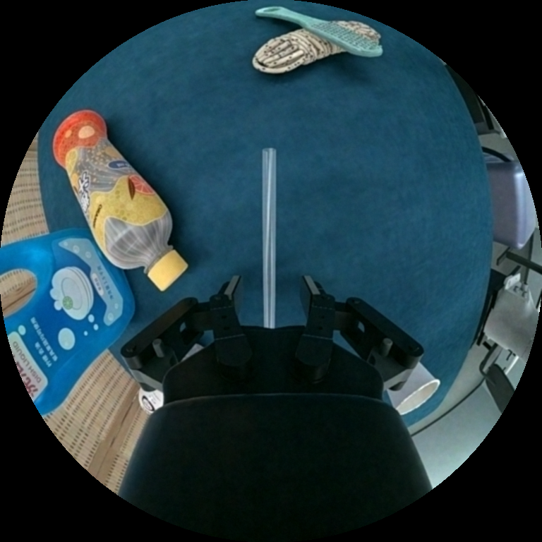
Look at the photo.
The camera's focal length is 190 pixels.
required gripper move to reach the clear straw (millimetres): left by 1 / up by 62 / forward by 14
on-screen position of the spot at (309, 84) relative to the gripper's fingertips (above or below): above
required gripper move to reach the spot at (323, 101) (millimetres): right by 48 / up by 172 / forward by 24
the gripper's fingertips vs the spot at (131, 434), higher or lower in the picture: higher
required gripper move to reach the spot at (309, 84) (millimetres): right by 36 / up by 193 / forward by 24
